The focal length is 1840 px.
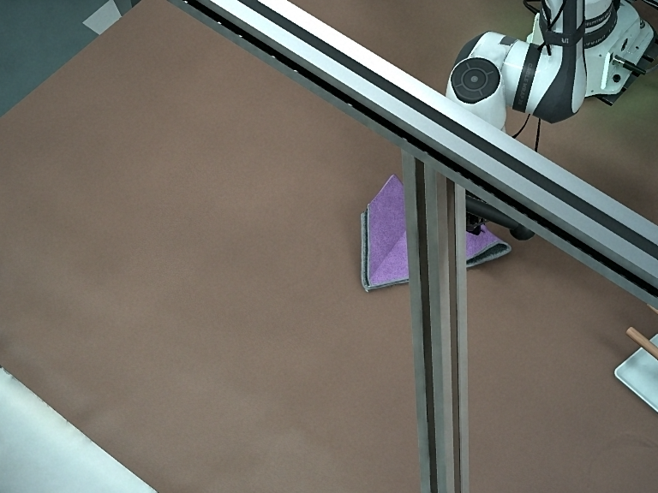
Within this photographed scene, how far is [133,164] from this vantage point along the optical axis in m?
3.019

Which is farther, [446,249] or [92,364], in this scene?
[92,364]

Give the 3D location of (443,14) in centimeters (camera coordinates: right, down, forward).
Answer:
(19.7, -39.9, 316.6)

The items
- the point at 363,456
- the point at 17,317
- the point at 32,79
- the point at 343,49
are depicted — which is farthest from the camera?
the point at 32,79

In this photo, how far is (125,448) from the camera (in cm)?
271.5

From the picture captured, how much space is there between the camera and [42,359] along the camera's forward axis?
9.221ft

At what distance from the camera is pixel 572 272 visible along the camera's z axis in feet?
9.323

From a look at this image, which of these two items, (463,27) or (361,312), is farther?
(463,27)

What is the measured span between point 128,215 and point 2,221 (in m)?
0.206

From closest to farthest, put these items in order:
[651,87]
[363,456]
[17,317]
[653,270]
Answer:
[653,270]
[363,456]
[17,317]
[651,87]

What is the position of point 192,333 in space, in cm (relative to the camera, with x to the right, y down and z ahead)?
(-21.0, 13.4, 282.3)

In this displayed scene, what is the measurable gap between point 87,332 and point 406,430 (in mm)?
523

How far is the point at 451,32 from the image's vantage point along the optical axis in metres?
3.141

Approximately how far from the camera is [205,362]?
9.155 feet

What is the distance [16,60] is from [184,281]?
1452mm

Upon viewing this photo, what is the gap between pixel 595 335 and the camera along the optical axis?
2774mm

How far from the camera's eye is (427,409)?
1823 millimetres

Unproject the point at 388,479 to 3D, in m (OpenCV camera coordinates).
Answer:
(0.086, 0.337, 2.654)

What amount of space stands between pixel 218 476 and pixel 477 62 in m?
0.707

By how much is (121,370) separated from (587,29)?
2.980ft

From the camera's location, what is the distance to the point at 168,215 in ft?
9.693

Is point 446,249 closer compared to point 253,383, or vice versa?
point 446,249

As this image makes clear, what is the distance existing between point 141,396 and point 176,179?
1.344 ft
